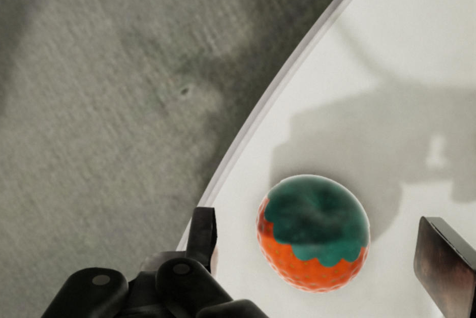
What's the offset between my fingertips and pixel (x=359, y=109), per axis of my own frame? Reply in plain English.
Roughly 0.9 inches to the right, 1.4 inches up and 1.3 inches forward.

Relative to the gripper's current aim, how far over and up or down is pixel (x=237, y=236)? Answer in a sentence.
Jog 1.0 inches to the left and 0.9 inches down.

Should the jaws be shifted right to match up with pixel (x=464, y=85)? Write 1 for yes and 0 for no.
1

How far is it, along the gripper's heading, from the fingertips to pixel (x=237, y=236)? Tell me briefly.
Roughly 1.3 inches.

